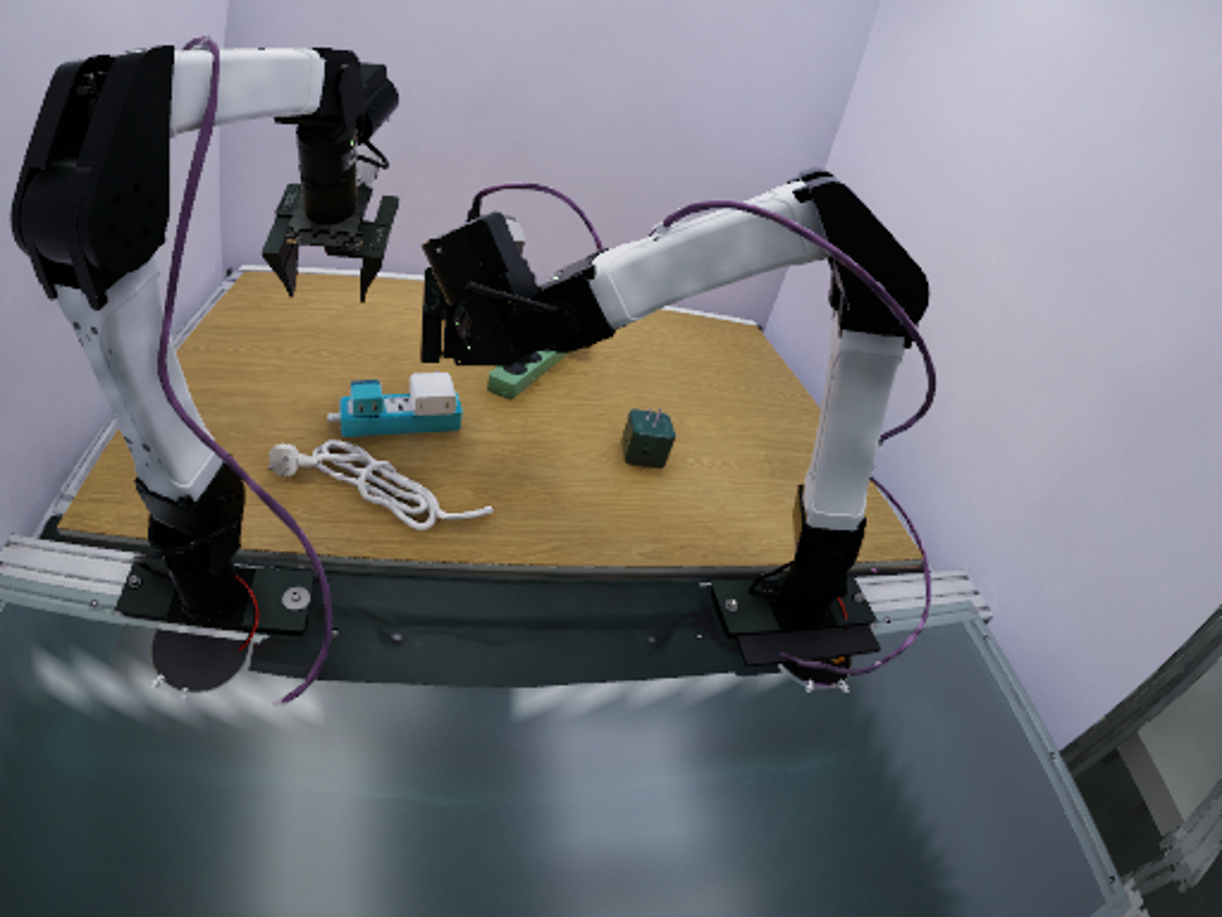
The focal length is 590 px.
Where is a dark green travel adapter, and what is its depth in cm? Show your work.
Position in the image: (652, 426)
Opposite edges: (647, 410), (647, 467)
Apparent size = 467 - 410 = 57 px
Physical size ~ 7.3 cm
Distance = focal length * physical size / apparent size = 590 * 7.3 / 57 = 75.6 cm
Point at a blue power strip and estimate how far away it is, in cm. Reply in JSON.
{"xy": [397, 423], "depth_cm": 69.8}
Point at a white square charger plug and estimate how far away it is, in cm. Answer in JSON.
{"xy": [440, 390], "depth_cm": 70.4}
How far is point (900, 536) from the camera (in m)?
0.79
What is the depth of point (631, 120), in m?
0.99
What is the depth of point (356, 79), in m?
0.40
